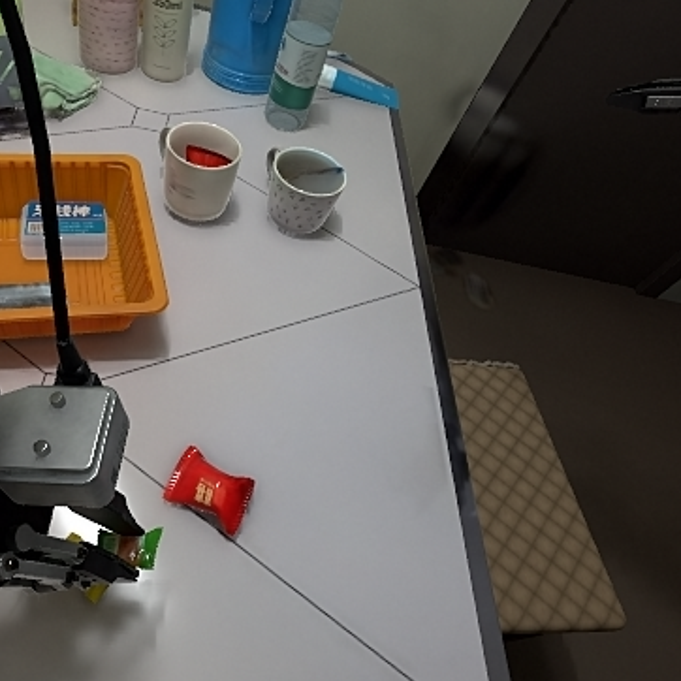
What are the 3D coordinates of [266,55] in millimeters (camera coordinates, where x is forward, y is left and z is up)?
(732, 112, 396)

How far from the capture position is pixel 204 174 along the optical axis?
1.710ft

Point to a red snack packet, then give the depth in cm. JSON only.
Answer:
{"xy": [189, 482], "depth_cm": 39.8}

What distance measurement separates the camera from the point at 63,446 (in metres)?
0.180

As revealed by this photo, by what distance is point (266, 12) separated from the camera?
0.660 m

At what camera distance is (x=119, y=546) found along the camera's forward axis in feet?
0.994

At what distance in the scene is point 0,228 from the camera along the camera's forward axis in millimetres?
482

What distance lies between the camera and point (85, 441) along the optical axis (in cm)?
18.2

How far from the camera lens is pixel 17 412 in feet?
0.609

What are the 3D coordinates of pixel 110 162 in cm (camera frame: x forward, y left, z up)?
(50.3, 23.6, 18.0)

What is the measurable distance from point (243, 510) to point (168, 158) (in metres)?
0.352

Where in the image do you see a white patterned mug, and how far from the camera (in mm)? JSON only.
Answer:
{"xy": [290, 194], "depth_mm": 573}

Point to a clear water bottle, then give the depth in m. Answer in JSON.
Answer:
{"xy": [300, 53], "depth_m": 0.654}

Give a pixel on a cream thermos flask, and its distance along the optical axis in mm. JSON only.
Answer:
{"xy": [172, 40], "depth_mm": 674}

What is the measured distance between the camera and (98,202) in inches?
20.56

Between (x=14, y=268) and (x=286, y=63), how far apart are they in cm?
42.1

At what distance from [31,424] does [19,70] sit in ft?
0.397
